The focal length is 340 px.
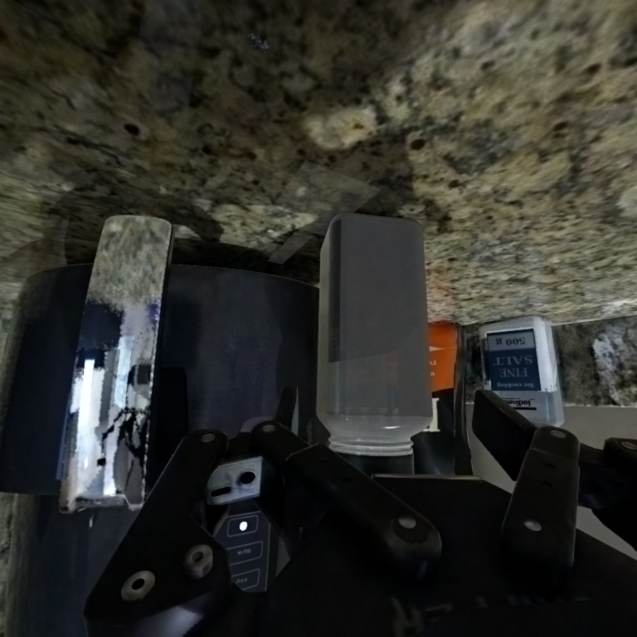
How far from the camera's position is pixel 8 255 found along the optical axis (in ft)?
0.89

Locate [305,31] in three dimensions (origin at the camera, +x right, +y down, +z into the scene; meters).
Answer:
(-0.004, -0.087, 0.102)

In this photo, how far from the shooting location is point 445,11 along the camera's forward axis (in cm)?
9.6

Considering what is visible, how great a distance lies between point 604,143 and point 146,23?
0.583 ft

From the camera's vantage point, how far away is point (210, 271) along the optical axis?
0.719 ft

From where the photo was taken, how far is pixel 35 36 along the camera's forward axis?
0.346ft

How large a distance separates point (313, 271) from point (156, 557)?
0.24m

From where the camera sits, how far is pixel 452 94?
0.398 ft

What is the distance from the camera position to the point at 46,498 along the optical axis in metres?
0.23

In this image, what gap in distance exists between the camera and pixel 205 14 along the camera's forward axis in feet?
0.32

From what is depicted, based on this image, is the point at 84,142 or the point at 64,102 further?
the point at 84,142

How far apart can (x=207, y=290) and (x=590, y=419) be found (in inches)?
19.15

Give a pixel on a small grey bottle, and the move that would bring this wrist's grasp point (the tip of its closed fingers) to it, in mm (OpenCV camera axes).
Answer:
[360,349], offset (-10, -22, 7)

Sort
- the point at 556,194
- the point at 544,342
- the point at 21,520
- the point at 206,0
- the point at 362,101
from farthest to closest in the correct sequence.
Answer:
the point at 544,342, the point at 21,520, the point at 556,194, the point at 362,101, the point at 206,0

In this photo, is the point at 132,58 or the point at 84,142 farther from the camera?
the point at 84,142

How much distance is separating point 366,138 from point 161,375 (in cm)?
16.3

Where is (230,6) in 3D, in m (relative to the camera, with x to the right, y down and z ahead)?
(-0.025, -0.089, 0.096)

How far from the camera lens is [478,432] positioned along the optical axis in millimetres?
152
